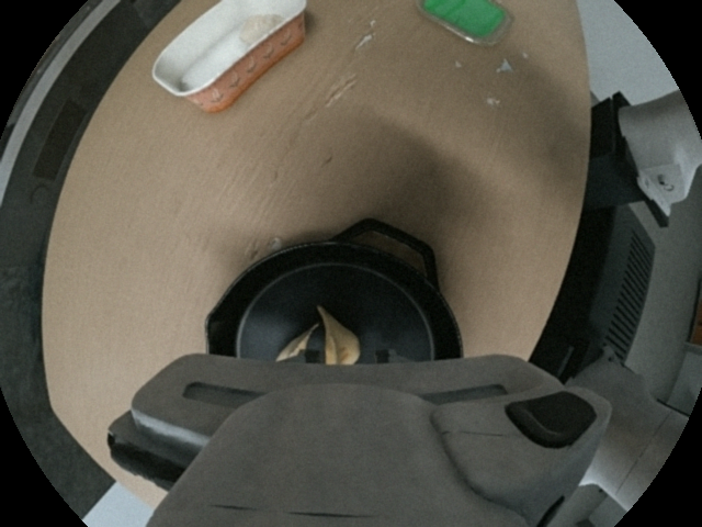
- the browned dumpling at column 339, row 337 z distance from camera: 185 millimetres
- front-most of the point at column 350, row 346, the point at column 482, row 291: the point at column 350, row 346
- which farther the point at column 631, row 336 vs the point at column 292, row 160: the point at column 631, row 336
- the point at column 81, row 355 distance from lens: 217 millimetres
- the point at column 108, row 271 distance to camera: 215 millimetres
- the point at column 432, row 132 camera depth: 214 millimetres
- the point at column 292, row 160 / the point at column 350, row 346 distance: 166 millimetres
